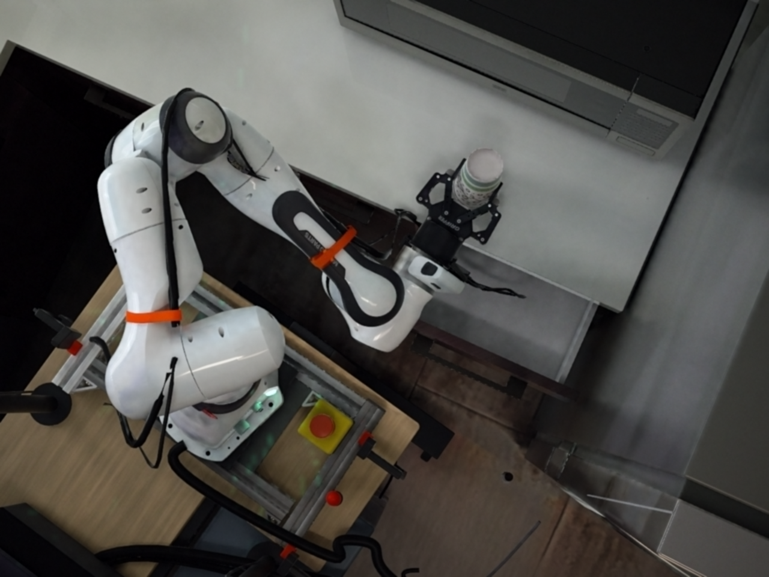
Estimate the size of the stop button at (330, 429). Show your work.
True span ≈ 7.6 cm
Endpoints: (308, 414), (344, 439)
Span in pixels = √((344 - 308)² + (439 - 414)²) = 44 px
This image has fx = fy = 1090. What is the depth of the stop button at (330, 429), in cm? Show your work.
Depth = focal length · true span / span in pixels = 1090 · 7.6 / 44 = 188.3 cm
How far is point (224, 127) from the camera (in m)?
1.55
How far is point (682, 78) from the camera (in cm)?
160.0
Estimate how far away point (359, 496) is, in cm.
188.2
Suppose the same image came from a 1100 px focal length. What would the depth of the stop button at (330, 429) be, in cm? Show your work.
Depth = focal length · true span / span in pixels = 1100 · 7.6 / 44 = 190.0 cm
